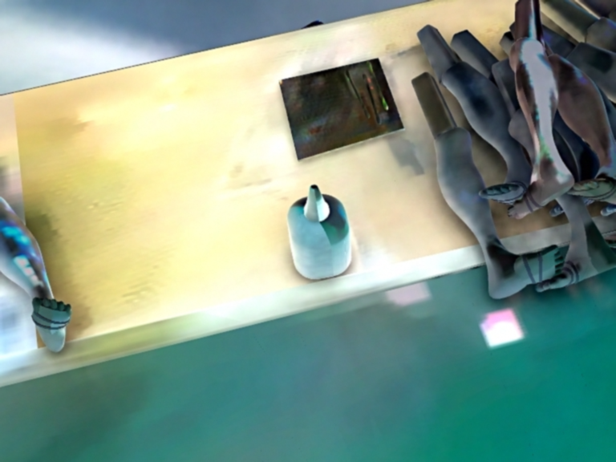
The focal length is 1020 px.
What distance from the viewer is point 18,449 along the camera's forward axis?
882 mm

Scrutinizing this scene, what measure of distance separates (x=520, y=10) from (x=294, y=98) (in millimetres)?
253

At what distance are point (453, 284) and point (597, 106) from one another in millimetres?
222

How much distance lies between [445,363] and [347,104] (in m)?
0.322

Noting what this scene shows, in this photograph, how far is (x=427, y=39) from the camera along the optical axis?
3.600ft

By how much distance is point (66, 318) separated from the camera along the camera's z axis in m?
0.895

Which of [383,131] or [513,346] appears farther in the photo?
[383,131]

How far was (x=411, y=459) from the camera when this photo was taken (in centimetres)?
85.2

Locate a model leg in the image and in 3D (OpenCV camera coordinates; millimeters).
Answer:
(528, 81), at (207, -140, 954)

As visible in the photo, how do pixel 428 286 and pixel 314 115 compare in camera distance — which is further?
pixel 314 115

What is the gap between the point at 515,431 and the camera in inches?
33.86

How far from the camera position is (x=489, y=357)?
0.903 m

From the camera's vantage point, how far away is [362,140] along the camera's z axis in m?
1.055

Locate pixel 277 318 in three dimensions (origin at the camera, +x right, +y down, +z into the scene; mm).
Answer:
(-28, 81, 942)

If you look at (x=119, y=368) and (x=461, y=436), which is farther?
(x=119, y=368)

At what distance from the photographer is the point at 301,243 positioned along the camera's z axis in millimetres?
917

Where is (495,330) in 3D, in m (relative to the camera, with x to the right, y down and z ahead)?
(0.169, 0.090, 0.919)

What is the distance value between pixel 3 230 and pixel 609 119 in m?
0.601
